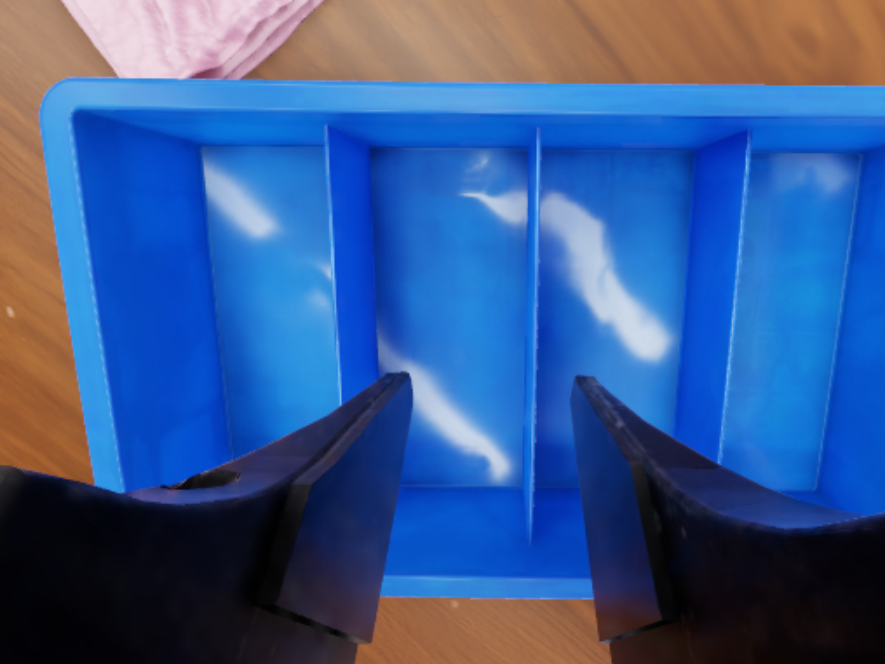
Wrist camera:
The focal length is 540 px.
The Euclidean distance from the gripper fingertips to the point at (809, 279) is twenty-two centimetres.
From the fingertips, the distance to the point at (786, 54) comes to twenty-four centimetres.
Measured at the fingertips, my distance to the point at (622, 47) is twenty centimetres.
